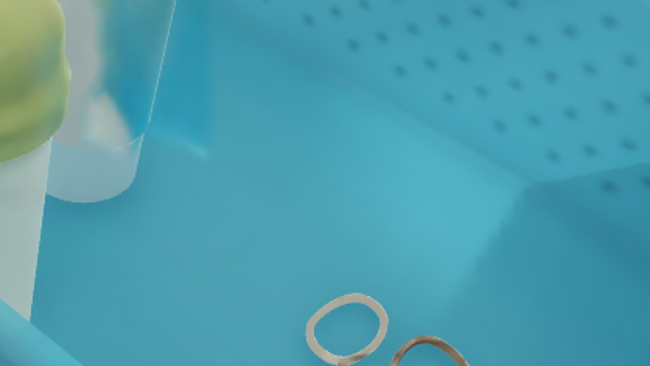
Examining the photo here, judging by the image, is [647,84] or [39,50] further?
[647,84]

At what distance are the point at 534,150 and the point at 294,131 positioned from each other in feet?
0.28

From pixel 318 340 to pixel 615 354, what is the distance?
9.3cm

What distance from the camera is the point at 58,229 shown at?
0.679 feet

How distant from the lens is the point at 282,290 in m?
0.22

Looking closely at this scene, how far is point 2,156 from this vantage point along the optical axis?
12.3cm

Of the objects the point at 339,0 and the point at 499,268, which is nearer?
the point at 499,268

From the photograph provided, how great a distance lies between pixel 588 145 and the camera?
0.921 feet

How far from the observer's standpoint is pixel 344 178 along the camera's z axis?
264 millimetres

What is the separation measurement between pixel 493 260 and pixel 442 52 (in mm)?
80

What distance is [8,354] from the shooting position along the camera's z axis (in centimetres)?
9.4

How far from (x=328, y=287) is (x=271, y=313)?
0.071 ft

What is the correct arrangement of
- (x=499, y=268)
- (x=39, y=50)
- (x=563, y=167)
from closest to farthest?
(x=39, y=50) → (x=499, y=268) → (x=563, y=167)

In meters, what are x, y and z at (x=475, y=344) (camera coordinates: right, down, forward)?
(0.042, 0.045, 0.227)

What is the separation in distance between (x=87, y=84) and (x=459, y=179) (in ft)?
0.48

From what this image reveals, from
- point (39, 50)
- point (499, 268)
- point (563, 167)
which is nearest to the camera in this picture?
point (39, 50)

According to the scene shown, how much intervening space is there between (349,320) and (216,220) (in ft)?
0.16

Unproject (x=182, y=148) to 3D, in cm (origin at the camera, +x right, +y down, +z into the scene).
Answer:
(-4.6, -1.1, 24.9)

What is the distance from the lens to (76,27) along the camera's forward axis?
17.9 cm

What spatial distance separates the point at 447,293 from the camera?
239 millimetres

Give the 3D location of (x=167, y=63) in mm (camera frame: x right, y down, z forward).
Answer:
(-58, -44, 282)

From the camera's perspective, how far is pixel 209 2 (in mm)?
321

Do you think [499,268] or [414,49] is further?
[414,49]
